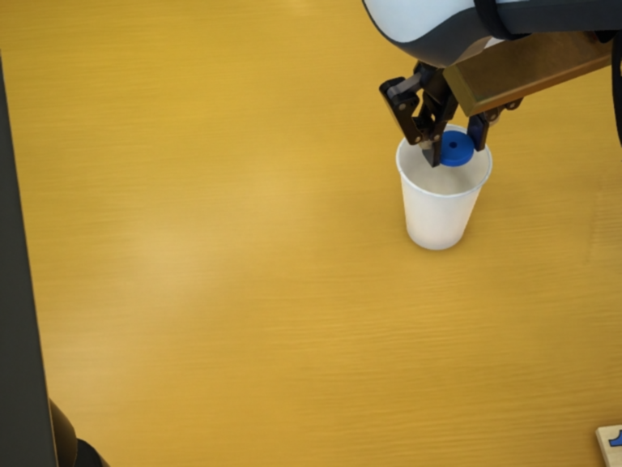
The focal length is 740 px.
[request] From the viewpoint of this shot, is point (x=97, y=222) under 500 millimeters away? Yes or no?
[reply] No.
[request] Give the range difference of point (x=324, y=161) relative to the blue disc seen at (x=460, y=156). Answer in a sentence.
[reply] It's 181 millimeters farther away.
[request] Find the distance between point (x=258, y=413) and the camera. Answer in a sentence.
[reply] Its depth is about 678 millimeters.
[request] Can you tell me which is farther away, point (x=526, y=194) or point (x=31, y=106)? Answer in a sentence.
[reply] That's point (x=31, y=106).
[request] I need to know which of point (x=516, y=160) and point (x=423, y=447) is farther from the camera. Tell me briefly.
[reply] Farther: point (x=516, y=160)
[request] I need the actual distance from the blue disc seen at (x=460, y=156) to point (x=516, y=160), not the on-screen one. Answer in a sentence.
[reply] That's roughly 189 millimeters.
